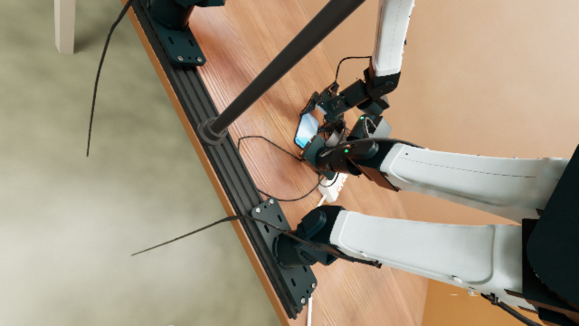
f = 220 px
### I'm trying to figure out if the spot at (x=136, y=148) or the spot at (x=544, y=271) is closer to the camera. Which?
The spot at (x=544, y=271)

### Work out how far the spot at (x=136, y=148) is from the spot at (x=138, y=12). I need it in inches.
30.0 inches

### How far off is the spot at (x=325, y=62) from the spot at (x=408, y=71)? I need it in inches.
13.5 inches

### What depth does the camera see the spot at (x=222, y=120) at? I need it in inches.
15.0 inches

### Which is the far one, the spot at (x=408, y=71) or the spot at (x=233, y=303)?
The spot at (x=233, y=303)

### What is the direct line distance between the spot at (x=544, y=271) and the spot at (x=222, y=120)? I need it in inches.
15.6 inches

